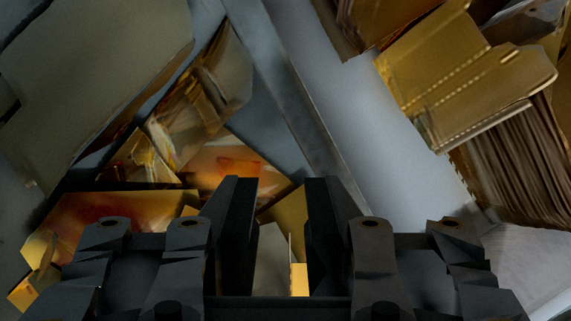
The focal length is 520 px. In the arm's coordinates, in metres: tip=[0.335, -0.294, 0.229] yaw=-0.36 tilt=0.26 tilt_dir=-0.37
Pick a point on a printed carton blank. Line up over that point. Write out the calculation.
Printed carton blank: at (201, 104)
Spot straight below the gripper: (219, 127)
Gap right in the picture ≈ -0.012 m
Gap up in the picture ≈ 0.017 m
Picture right, in the arm's axes = (cos(yaw), sin(yaw)) = (cos(-0.36), sin(-0.36)) = (0.936, -0.352)
Picture up, in the arm's axes = (-sin(yaw), cos(yaw)) = (0.352, 0.936)
Move = gap right × picture right + gap up × picture up = -0.012 × (0.936, -0.352) + 0.017 × (0.352, 0.936) = (-0.005, 0.020) m
Goal = tip + move = (0.335, -0.294) + (-0.005, 0.020) = (0.330, -0.274) m
Distance to move = √((-0.005)² + 0.020²) = 0.021 m
Lined up before the move (within 0.02 m)? 0.021 ≥ 0.02, so no
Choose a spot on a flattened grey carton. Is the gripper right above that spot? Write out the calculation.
Flattened grey carton: at (126, 39)
Spot straight below the gripper: (219, 127)
Gap right in the picture ≈ -0.053 m
Gap up in the picture ≈ 0.057 m
Picture right, in the arm's axes = (cos(yaw), sin(yaw)) = (cos(-0.36), sin(-0.36)) = (0.936, -0.352)
Picture up, in the arm's axes = (-sin(yaw), cos(yaw)) = (0.352, 0.936)
Move = gap right × picture right + gap up × picture up = -0.053 × (0.936, -0.352) + 0.057 × (0.352, 0.936) = (-0.030, 0.072) m
Goal = tip + move = (0.335, -0.294) + (-0.030, 0.072) = (0.305, -0.222) m
Distance to move = √((-0.030)² + 0.072²) = 0.078 m
Lined up (within 0.02 m)? 0.078 ≥ 0.02, so no
